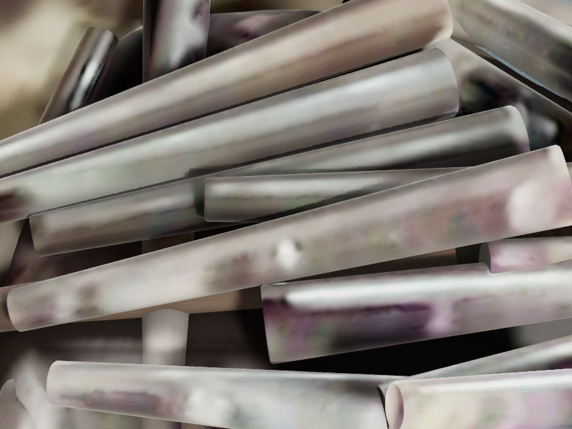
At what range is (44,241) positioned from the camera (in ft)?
1.414

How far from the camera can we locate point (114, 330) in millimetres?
438

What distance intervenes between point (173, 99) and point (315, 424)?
116 mm

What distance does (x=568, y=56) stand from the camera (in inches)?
18.27

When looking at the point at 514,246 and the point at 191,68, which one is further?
the point at 191,68

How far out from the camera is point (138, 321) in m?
0.439

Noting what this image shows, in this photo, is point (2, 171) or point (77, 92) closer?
point (2, 171)

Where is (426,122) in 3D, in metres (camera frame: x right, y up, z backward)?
(0.045, 0.030, -0.461)

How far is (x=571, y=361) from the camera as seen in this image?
39.6 cm

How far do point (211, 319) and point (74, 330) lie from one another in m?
0.043

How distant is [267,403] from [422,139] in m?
0.100

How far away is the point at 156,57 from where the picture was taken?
0.475m

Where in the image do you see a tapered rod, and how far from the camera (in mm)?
(264, 249), 412 mm

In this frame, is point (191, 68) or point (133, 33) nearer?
point (191, 68)

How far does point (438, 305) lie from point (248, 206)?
6.3 cm

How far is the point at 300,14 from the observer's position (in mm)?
497

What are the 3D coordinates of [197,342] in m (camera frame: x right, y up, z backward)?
(-0.027, -0.039, -0.436)

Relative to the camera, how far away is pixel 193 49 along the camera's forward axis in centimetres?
47.8
